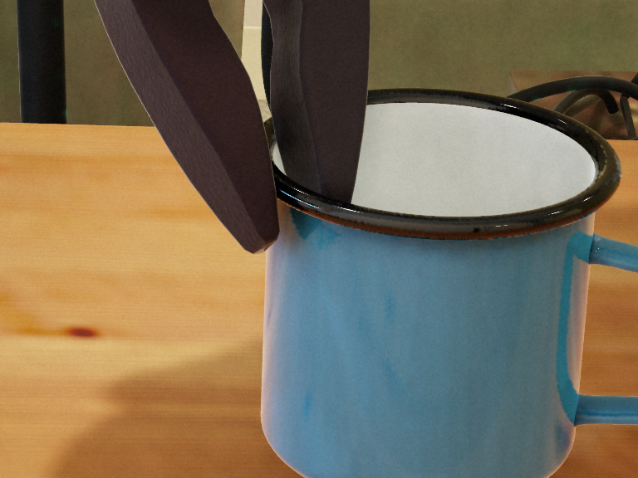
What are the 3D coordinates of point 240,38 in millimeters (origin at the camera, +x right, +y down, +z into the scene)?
(-55, -141, 1468)

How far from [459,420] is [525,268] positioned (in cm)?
4.0

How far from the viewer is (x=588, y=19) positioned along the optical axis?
59.27 inches

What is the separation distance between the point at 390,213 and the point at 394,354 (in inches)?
1.45

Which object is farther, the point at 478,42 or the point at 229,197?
the point at 478,42

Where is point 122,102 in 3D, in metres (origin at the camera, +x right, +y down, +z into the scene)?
(-0.132, -0.092, 1.404)

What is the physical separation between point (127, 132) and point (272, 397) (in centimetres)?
28.8

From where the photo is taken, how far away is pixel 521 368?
49.3cm

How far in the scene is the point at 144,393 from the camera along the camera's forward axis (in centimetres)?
59.5

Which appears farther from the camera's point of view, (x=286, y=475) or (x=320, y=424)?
(x=286, y=475)

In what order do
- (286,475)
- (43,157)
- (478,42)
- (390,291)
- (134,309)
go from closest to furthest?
(390,291)
(286,475)
(134,309)
(43,157)
(478,42)

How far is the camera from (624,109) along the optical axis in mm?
1242

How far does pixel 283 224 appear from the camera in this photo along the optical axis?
49.6cm

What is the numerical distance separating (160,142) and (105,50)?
0.611m

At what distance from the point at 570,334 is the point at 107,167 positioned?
0.290m

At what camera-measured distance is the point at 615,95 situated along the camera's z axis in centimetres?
131.9

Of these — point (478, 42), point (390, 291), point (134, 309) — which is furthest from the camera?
point (478, 42)

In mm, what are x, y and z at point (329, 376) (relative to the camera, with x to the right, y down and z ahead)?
(2, 33, 495)

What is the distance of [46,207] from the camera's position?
717 millimetres

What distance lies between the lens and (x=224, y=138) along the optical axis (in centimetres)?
47.7

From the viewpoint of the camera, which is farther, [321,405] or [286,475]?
[286,475]

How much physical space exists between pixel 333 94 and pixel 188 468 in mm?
123

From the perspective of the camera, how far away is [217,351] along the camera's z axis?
2.041ft
